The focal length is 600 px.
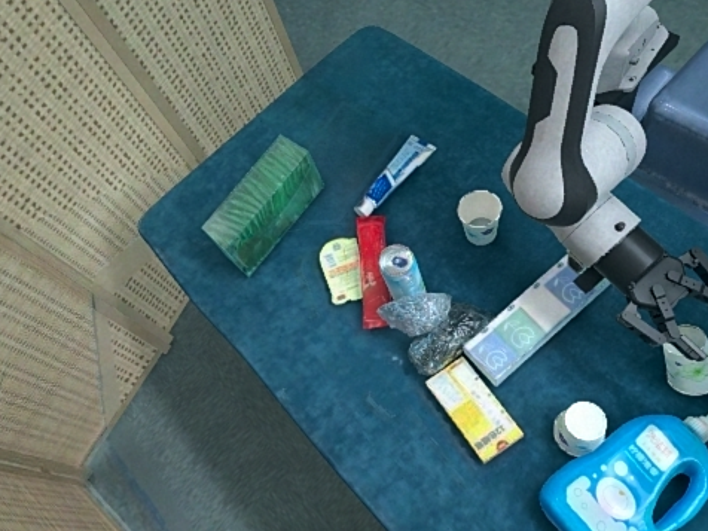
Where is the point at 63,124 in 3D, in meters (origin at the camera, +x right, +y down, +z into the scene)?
(-0.675, -0.327, 1.368)

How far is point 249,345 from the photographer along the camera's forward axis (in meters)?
1.08

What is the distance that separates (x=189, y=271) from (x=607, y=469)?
80.4 cm

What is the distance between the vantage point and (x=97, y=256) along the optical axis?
5.224ft

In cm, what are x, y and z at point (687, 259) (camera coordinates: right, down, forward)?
(42.4, -0.7, 77.9)

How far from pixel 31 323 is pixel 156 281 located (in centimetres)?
43.2

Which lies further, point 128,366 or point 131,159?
point 128,366

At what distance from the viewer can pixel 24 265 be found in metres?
1.39

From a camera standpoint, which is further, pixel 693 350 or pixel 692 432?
pixel 692 432

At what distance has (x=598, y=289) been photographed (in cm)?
94.4

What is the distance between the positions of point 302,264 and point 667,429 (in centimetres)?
64.4

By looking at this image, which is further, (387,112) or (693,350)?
(387,112)

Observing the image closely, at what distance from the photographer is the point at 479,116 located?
1.19 metres

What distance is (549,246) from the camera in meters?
1.04

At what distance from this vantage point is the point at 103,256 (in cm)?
161.1

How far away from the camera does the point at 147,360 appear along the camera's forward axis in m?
1.92

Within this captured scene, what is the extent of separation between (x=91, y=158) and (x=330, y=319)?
0.82 meters
